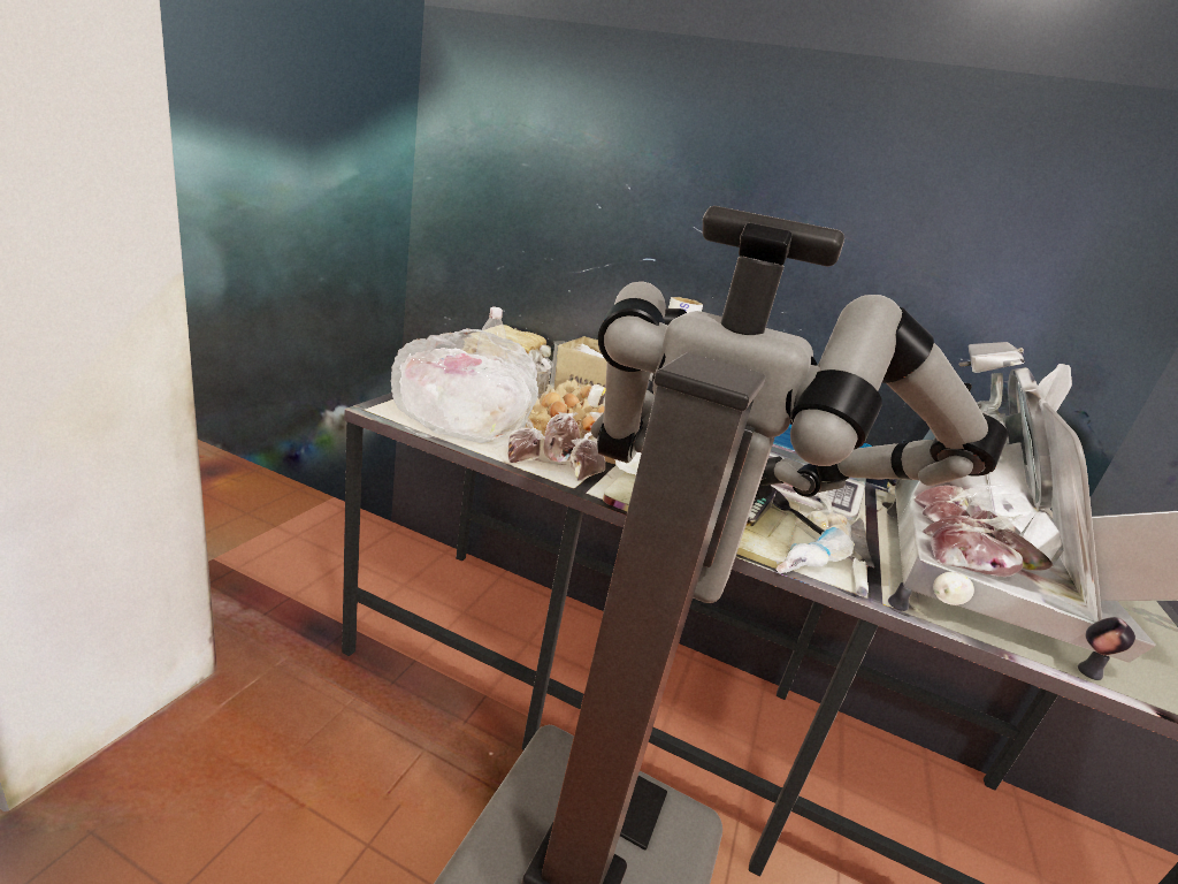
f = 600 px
1. The stained cream cutting board at 752,546 — depth?
118.9 cm
2. How much distance separates the camera from the large clear bag at 448,401?
138.1 cm
3. Width across the meat bag at 964,540, please.
8.1 cm
4. Looking at the picture, what's the actual width of the large clear bag at 448,401?
36.0 cm
